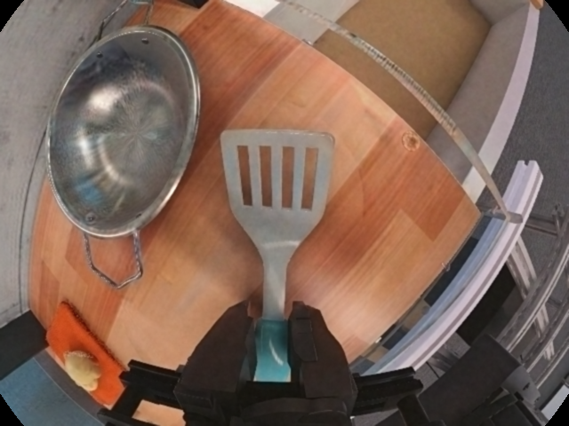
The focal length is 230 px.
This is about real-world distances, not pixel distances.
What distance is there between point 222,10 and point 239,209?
10.9 centimetres

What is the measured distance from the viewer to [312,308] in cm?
8.9

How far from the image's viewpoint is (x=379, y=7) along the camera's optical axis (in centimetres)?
16.6

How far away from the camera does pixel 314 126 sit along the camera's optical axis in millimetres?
98

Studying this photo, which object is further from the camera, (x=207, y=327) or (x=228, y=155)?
(x=207, y=327)

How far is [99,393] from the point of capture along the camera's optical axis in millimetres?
128

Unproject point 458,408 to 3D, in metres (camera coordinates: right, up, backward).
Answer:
(0.122, -0.137, -0.087)

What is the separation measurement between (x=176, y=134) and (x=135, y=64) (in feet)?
0.156

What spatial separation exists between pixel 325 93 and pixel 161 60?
0.080m

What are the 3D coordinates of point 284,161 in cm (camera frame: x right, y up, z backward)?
(0.0, 2.3, -10.1)

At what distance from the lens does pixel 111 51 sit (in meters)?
0.071

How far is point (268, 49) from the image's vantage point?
9.2cm

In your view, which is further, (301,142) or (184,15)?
(184,15)

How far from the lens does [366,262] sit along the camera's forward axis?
108 millimetres

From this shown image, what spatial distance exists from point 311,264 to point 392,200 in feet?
0.162

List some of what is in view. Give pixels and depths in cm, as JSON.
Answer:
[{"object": "slotted spatula", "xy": [284, 224], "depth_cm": 8.3}, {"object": "yellow toy", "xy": [91, 369], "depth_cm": 10.9}, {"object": "metal wok", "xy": [132, 72], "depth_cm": 8.7}]

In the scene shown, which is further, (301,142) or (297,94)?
(297,94)

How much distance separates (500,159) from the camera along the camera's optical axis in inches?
23.05
